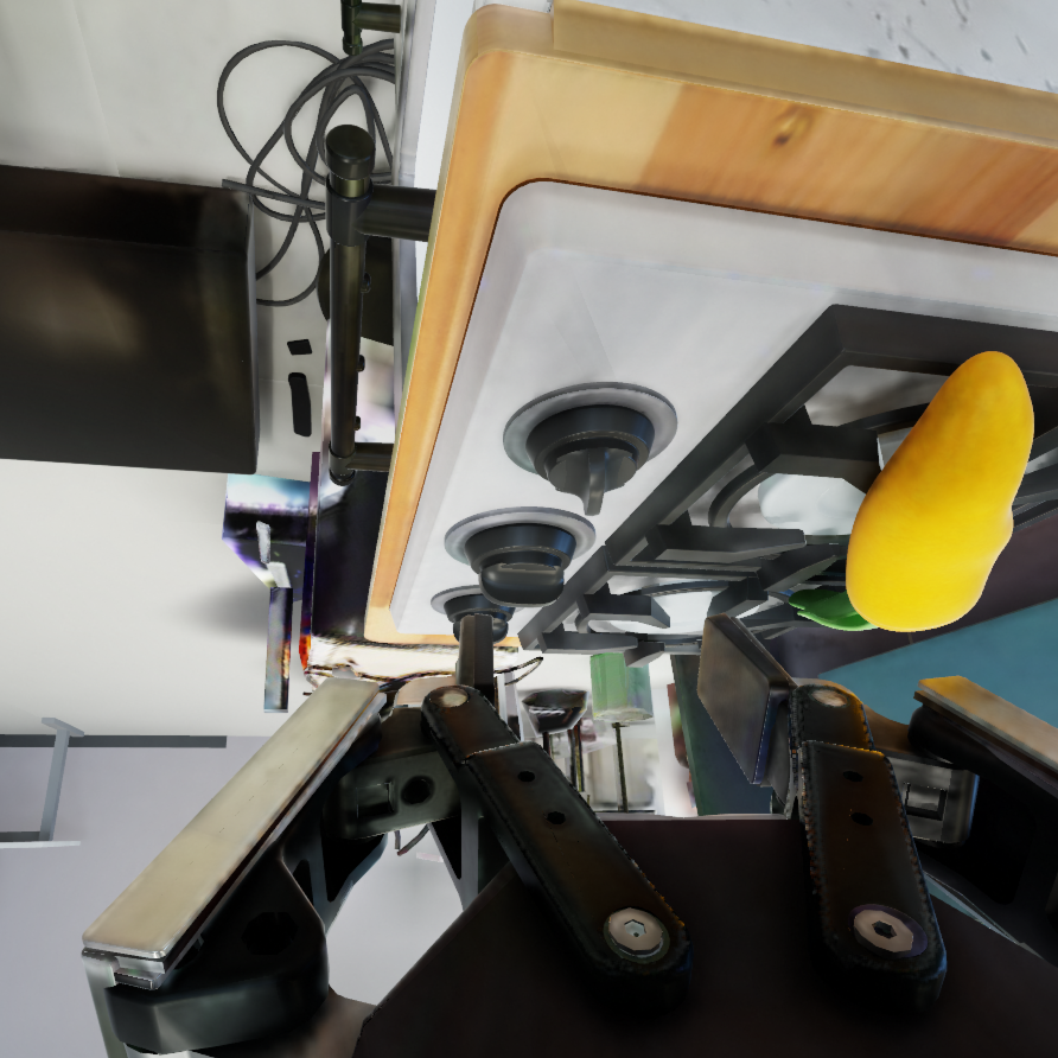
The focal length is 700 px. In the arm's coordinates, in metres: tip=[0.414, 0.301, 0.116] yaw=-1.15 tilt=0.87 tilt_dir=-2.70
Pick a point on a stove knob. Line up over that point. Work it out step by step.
Stove knob: pixel (569, 444)
Where the gripper would land: (576, 438)
Gap right in the image ≈ -0.002 m
Gap up in the image ≈ -0.001 m
Image right, in the arm's axes = (cos(yaw), sin(yaw)) = (cos(-1.15), sin(-1.15)) = (0.408, -0.913)
Image up, in the arm's axes = (-sin(yaw), cos(yaw)) = (0.913, 0.408)
Move = gap right × image right + gap up × image up = -0.002 × (0.408, -0.913) + (-0.001) × (0.913, 0.408) = (-0.002, 0.001) m
Target = tip + move = (0.414, 0.301) + (-0.002, 0.001) = (0.412, 0.302) m
Length of the move = √((-0.002)² + 0.001²) = 0.002 m
Lined up before moving (within 0.02 m)? 0.002 < 0.02, so yes
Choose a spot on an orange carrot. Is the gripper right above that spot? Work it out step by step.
Orange carrot: pixel (917, 568)
Where the gripper would land: (576, 438)
Gap right in the image ≈ 0.088 m
Gap up in the image ≈ -0.007 m
Image right, in the arm's axes = (cos(yaw), sin(yaw)) = (cos(-1.15), sin(-1.15)) = (0.408, -0.913)
Image up, in the arm's axes = (-sin(yaw), cos(yaw)) = (0.913, 0.408)
Move = gap right × image right + gap up × image up = 0.088 × (0.408, -0.913) + (-0.007) × (0.913, 0.408) = (0.030, -0.083) m
Target = tip + move = (0.414, 0.301) + (0.030, -0.083) = (0.444, 0.218) m
Length of the move = √(0.030² + (-0.083)²) = 0.088 m
Lined up (within 0.02 m)? 0.088 ≥ 0.02, so no
